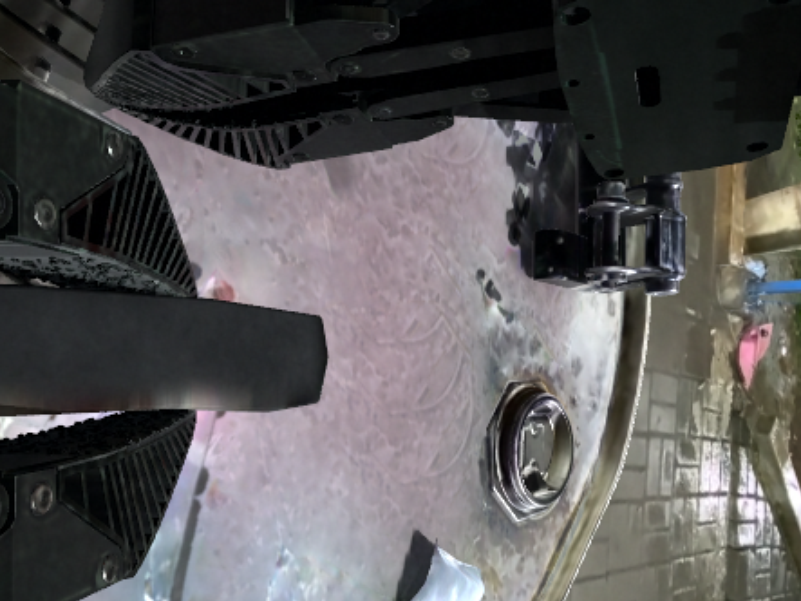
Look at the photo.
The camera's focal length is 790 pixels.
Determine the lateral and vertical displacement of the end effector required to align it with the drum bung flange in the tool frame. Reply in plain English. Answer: For the TCP to aim directly at the drum bung flange, the required in-plane correction is 6.8 cm to the right and 5.6 cm down.
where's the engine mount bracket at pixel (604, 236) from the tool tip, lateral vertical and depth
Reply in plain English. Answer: In the tool frame, the engine mount bracket is offset from the fingertips by 12.4 cm to the right, 6.8 cm up and 24.6 cm forward.
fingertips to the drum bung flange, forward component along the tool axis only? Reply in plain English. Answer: The drum bung flange lies ahead of the gripper tips, along the gripper axis, by 22.8 cm.
